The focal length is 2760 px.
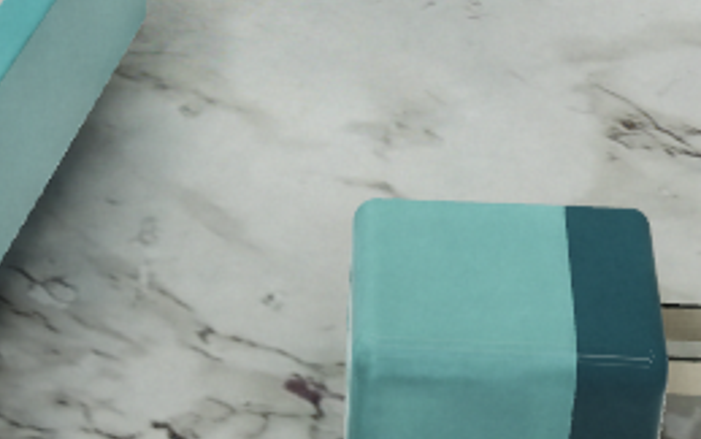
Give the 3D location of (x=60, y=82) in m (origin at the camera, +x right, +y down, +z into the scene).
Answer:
(-0.047, -0.022, 0.446)

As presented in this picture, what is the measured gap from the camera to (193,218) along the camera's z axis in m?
0.460

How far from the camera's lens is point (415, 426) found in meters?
0.399

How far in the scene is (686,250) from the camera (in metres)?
0.460

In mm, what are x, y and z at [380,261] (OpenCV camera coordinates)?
(4, 6, 408)

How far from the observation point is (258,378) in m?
0.427

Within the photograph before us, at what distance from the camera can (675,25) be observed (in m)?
0.516

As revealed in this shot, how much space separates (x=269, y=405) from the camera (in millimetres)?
422

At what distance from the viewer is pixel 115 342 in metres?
0.433

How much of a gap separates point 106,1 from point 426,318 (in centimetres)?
10.3

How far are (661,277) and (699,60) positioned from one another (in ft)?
0.220

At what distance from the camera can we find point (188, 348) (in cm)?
43.2
